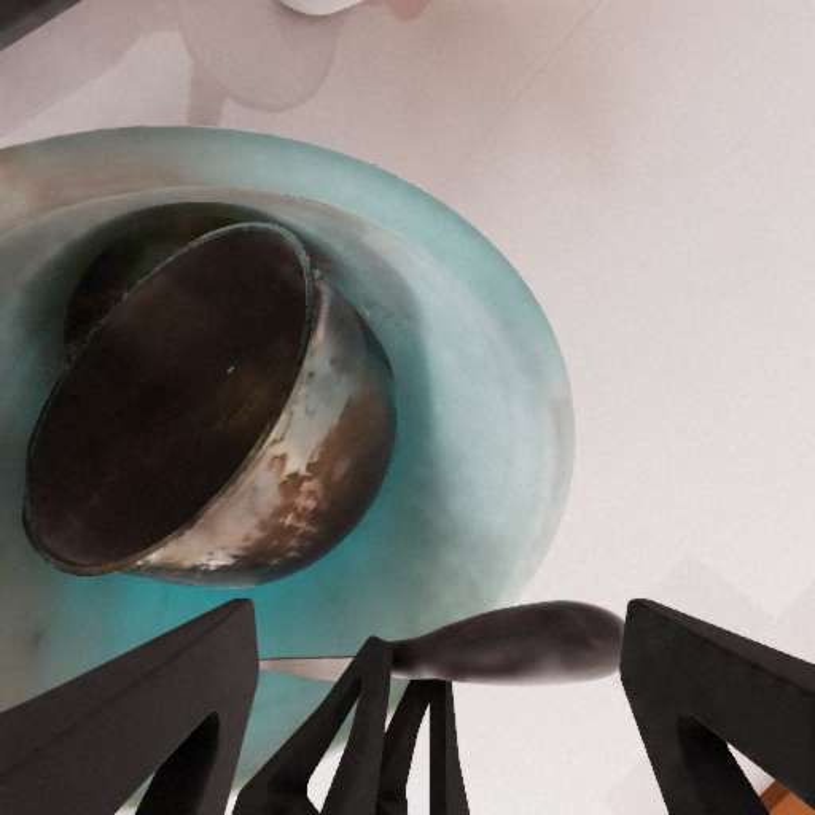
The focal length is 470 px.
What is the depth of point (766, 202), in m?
0.68
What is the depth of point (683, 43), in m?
0.53
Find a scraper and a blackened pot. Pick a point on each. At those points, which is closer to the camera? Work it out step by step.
Scraper: pixel (596, 637), depth ~ 12.5 cm
Blackened pot: pixel (287, 479), depth ~ 26.4 cm
Depths: 12.5 < 26.4
Closer to the camera: scraper
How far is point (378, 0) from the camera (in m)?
0.40
